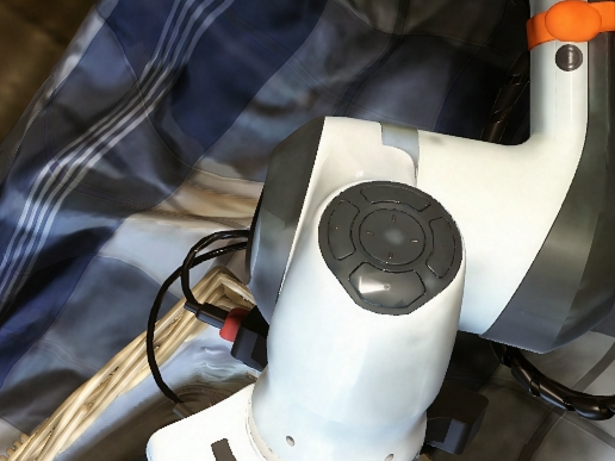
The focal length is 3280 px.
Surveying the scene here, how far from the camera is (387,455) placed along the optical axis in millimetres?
1591

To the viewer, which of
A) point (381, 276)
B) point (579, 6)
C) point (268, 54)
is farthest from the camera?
point (268, 54)

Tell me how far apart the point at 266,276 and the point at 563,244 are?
14.6 cm

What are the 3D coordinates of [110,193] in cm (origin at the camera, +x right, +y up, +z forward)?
(-14.4, 2.7, 239.6)

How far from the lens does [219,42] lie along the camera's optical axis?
2.374 metres

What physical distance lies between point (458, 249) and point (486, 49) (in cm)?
90.8

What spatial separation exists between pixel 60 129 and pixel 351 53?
0.749 ft

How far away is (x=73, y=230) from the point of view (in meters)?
2.396

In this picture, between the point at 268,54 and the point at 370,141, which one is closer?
the point at 370,141

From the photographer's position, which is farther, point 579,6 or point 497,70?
point 497,70

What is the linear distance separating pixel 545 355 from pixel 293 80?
0.277m

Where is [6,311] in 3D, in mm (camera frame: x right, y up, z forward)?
(-223, -60, 2424)

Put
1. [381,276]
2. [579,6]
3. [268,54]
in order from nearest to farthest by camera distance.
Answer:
[381,276] → [579,6] → [268,54]

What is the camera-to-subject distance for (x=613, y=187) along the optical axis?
1.622 m

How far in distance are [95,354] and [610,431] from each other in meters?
0.384

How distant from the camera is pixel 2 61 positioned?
307.9cm

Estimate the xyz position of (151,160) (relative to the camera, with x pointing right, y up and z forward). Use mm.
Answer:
(-114, 51, 2399)

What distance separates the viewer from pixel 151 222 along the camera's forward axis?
93.28 inches

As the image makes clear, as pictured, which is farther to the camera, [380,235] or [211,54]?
[211,54]

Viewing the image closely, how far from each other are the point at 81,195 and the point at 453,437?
766 mm

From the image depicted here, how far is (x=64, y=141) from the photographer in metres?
2.437

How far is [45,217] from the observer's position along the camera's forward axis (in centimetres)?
241.7

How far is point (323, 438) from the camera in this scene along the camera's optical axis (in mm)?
1572
